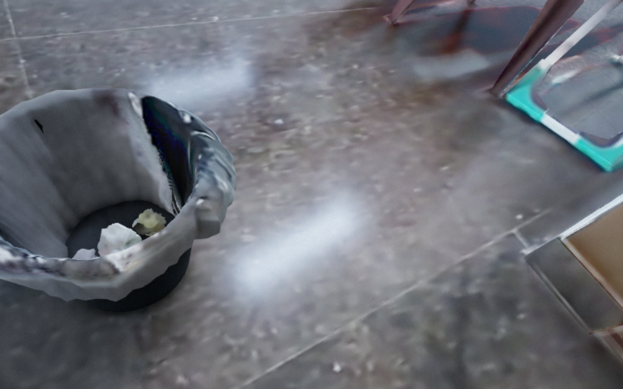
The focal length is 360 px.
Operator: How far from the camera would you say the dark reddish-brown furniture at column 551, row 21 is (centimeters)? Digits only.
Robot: 92.2
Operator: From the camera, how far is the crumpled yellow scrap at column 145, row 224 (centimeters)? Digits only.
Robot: 52.0
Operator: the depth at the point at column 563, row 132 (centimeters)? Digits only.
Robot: 104.1
